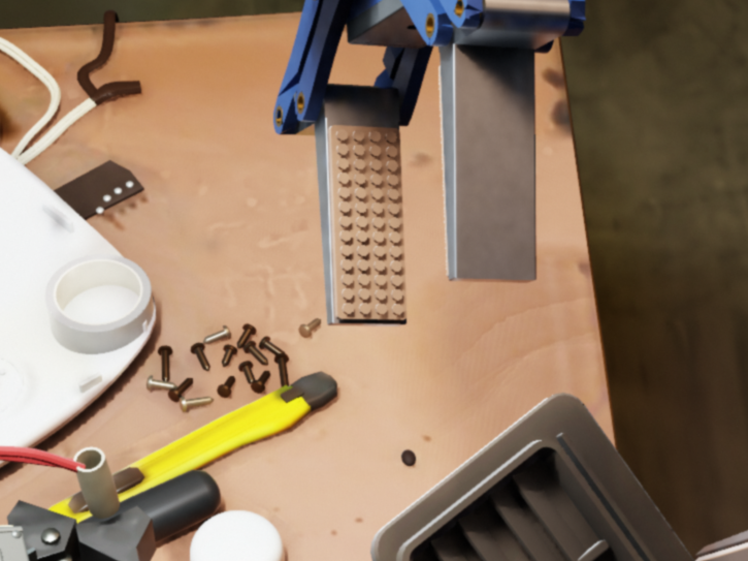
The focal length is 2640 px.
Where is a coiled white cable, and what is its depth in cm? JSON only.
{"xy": [84, 82], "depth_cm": 126.8}
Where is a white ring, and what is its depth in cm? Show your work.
Location: (102, 334)
Edges: (47, 313), (151, 294)
Span in the image = sqrt((151 - 47)**2 + (313 - 294)**2) = 106 px
Actual span ~ 4.5 cm
Distance = focal length * actual span / span in the image = 2640 * 4.5 / 106 = 112.1 cm
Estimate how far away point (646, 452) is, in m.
2.018
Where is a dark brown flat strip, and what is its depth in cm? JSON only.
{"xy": [116, 188], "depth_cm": 122.5}
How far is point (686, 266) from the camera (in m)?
2.141
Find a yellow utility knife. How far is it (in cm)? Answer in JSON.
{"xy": [161, 465], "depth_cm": 111.9}
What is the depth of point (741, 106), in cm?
226.0
